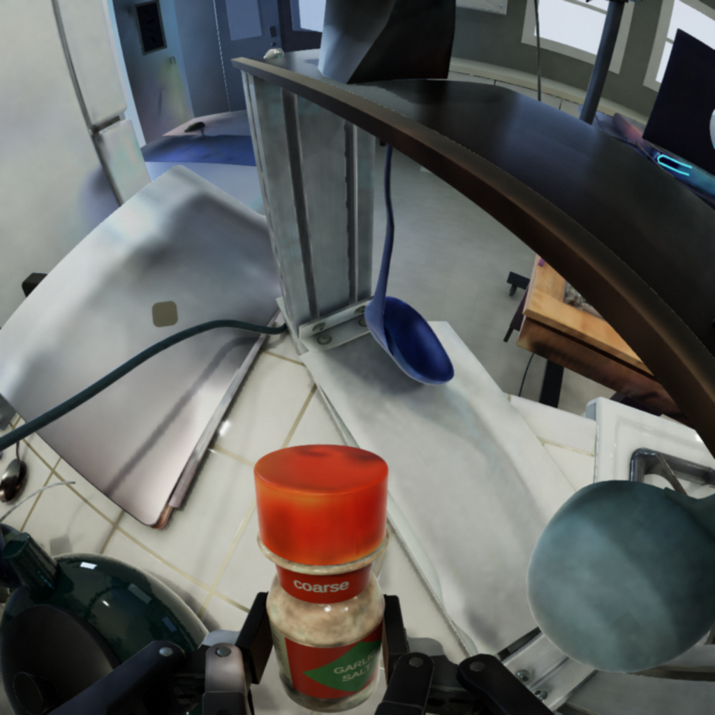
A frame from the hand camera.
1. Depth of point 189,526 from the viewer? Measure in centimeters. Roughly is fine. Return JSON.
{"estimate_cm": 26}
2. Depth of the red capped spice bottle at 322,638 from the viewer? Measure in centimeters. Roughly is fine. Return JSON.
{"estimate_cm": 9}
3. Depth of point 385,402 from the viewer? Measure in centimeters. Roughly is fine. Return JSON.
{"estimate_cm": 27}
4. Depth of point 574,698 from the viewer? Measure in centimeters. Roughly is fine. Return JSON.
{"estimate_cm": 12}
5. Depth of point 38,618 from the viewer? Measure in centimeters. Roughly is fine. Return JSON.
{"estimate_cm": 12}
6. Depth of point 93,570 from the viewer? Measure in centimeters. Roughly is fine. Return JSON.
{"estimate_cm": 17}
